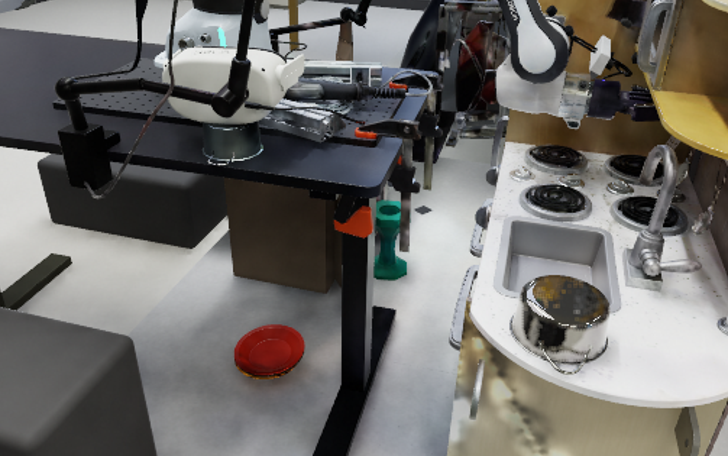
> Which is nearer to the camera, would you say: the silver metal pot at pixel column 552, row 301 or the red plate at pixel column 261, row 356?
the silver metal pot
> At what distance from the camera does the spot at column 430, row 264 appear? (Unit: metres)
approx. 2.05 m
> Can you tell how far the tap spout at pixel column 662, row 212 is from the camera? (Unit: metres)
approx. 0.94 m
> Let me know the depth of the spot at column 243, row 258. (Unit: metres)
approx. 1.92 m
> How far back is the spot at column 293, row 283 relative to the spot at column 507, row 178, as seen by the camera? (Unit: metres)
approx. 0.62 m
